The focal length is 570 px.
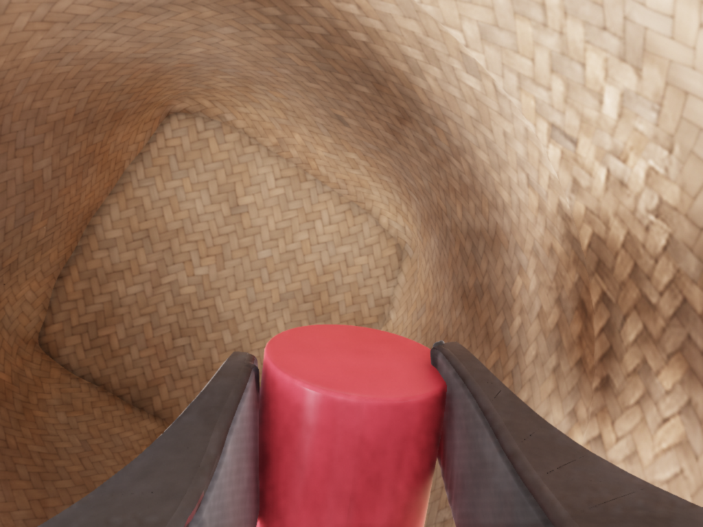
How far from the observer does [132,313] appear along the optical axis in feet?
0.979

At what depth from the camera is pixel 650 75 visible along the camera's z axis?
114 mm

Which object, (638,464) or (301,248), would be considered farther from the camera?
(301,248)

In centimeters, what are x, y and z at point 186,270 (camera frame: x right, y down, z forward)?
(-8.7, 0.4, 30.2)

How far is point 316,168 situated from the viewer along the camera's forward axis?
310 millimetres

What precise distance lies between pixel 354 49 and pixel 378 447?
134 millimetres

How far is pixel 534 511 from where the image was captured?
6.2 centimetres

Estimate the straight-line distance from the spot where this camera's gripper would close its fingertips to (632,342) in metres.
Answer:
0.074

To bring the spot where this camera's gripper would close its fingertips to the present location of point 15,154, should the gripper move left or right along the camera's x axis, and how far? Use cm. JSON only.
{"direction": "left", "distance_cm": 12.8}

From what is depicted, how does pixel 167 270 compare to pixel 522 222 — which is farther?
pixel 167 270

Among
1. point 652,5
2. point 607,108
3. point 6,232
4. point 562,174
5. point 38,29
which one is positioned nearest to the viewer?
point 652,5

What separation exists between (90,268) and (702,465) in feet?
0.901

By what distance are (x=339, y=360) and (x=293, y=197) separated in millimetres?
216

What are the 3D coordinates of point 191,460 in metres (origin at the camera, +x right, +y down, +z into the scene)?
(-0.021, 0.025, 0.073)

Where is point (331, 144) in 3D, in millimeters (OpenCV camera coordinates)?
(-10, -59, 285)

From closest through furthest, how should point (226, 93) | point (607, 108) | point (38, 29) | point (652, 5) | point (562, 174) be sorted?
point (652, 5) < point (607, 108) < point (562, 174) < point (38, 29) < point (226, 93)

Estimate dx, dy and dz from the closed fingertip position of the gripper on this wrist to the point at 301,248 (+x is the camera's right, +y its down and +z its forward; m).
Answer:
(-0.027, -0.031, 0.196)

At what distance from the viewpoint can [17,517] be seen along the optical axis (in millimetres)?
205

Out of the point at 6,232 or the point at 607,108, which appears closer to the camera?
the point at 607,108

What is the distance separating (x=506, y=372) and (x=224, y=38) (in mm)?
157

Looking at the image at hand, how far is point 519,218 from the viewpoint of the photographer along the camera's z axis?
7.28 inches

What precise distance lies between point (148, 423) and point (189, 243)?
96 mm

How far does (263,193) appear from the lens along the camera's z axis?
1.013ft

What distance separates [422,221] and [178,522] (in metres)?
0.237

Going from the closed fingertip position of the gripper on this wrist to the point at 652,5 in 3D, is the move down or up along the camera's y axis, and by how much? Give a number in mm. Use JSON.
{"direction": "up", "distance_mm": 70}

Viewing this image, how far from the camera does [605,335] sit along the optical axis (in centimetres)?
15.1

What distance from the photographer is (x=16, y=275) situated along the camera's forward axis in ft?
0.858
